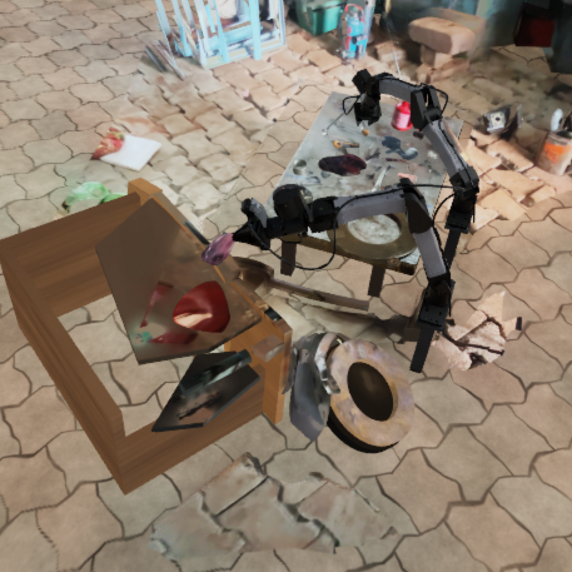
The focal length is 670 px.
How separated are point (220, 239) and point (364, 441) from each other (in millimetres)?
723

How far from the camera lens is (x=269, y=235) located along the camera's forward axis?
1.768m

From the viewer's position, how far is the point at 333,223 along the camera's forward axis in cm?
173.2

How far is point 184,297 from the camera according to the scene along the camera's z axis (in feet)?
6.220

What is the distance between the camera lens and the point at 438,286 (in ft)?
6.297

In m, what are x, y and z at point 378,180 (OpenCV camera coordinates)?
(0.335, -0.380, 2.415)

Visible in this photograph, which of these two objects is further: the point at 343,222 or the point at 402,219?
the point at 402,219

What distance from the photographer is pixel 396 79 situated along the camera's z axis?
234.7cm

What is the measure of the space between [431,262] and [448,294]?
0.161 m

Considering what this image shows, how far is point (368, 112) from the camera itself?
8.321 feet

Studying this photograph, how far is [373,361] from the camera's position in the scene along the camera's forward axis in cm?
212.3

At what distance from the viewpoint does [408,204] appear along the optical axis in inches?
66.38

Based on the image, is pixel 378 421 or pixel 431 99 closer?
pixel 378 421

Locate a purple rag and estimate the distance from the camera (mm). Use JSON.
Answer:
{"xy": [222, 248], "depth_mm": 1829}

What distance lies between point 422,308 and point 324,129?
0.966 meters

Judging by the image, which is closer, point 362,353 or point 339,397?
point 339,397

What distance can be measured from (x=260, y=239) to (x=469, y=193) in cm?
88.9

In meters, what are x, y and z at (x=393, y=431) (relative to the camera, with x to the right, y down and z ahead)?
(0.324, 0.437, 2.023)
